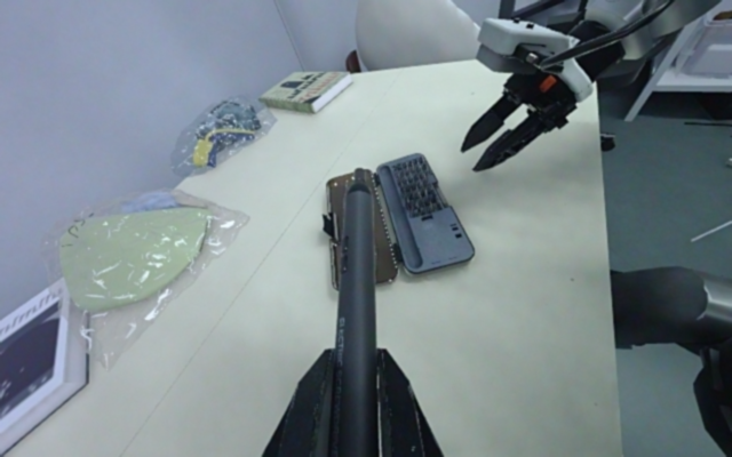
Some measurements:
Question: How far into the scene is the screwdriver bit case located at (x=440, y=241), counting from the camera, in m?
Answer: about 0.269 metres

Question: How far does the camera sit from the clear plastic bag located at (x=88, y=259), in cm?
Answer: about 34.8 centimetres

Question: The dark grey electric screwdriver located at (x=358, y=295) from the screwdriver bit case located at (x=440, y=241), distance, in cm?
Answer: about 19.9 centimetres

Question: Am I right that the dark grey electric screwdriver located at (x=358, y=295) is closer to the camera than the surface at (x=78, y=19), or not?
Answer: yes

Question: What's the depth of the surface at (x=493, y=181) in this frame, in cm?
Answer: about 32.3 centimetres

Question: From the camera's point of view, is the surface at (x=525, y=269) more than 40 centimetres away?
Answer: no

